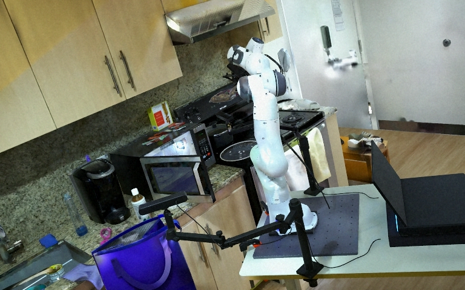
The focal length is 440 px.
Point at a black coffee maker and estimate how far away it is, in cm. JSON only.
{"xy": [92, 182], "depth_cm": 228.8}
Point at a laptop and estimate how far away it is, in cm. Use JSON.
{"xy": [436, 212], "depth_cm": 172.2}
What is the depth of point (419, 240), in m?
1.70
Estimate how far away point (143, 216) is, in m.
2.17
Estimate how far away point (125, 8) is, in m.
2.29
